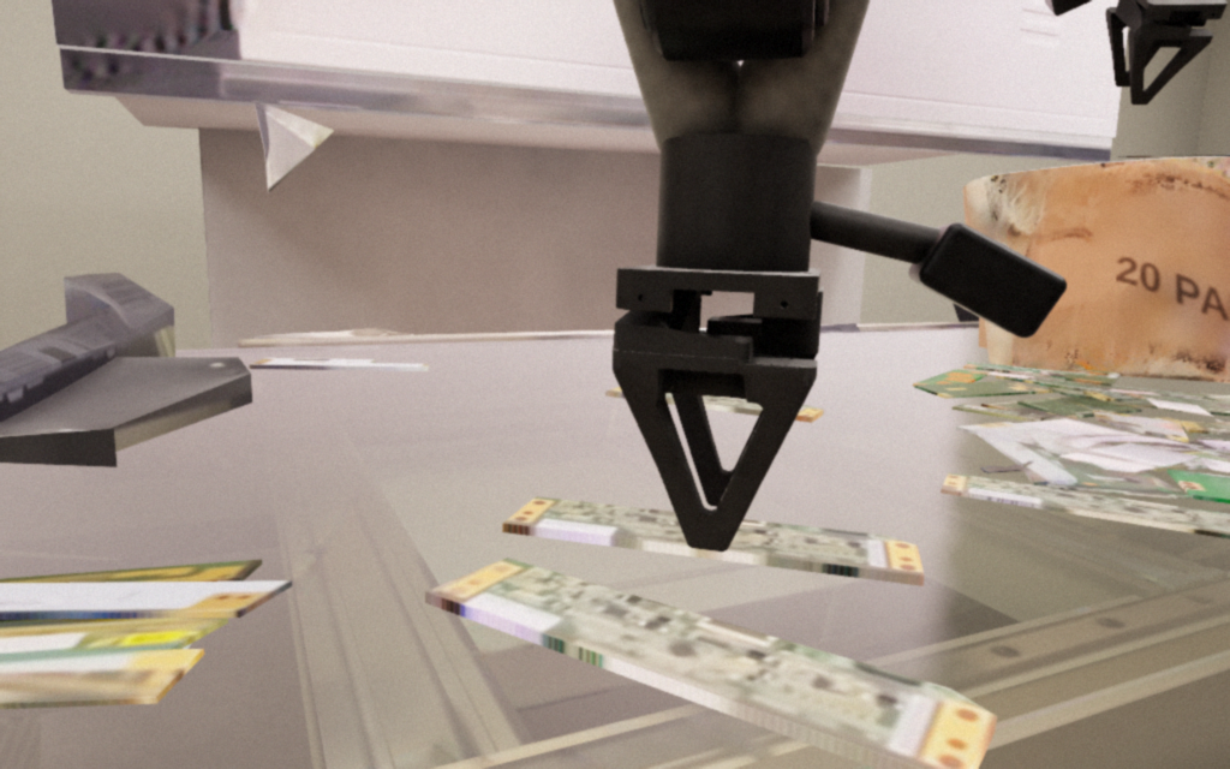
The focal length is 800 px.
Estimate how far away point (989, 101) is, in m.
1.05
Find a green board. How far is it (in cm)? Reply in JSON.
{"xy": [763, 540], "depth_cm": 30.7}
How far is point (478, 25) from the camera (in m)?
0.77
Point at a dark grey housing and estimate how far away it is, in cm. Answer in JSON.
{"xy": [119, 405], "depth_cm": 45.8}
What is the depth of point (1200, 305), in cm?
75.2
